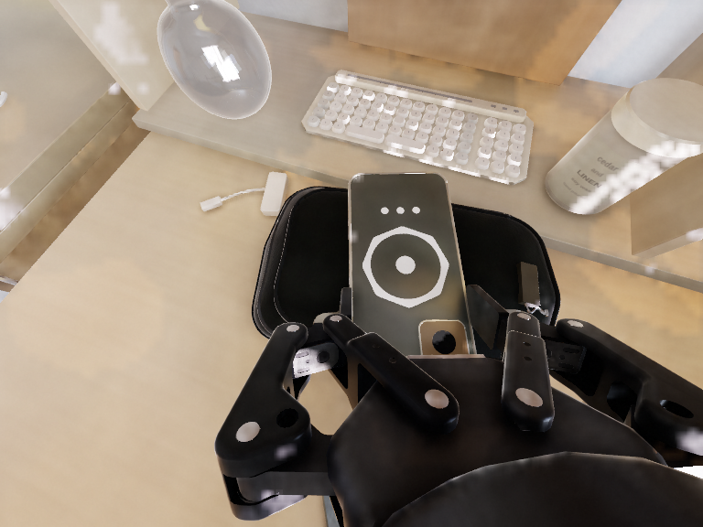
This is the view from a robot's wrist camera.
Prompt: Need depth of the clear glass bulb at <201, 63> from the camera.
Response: 26.3 cm

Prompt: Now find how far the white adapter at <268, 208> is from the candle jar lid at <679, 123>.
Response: 35.5 cm

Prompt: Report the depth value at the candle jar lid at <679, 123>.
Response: 19.0 cm

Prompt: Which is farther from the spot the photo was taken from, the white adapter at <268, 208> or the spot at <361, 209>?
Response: the white adapter at <268, 208>

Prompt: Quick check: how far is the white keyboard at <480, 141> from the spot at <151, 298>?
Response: 41.3 cm

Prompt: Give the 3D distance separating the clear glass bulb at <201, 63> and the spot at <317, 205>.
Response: 19.8 cm

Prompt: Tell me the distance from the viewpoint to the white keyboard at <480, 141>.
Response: 31.4 cm

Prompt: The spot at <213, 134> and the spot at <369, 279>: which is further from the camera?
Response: the spot at <213, 134>

